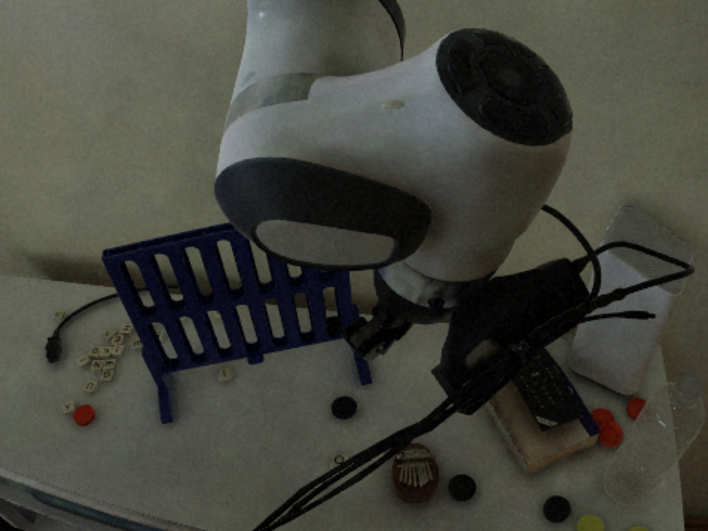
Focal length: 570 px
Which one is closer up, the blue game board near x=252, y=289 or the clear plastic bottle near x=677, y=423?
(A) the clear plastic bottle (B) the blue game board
(A) the clear plastic bottle
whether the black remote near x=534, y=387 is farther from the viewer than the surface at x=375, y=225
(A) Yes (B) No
(A) Yes
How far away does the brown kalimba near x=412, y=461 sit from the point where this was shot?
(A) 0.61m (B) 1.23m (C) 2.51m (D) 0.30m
(A) 0.61m
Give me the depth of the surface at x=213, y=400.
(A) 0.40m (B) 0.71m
(B) 0.71m
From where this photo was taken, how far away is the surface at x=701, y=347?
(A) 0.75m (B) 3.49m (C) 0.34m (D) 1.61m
(A) 0.75m
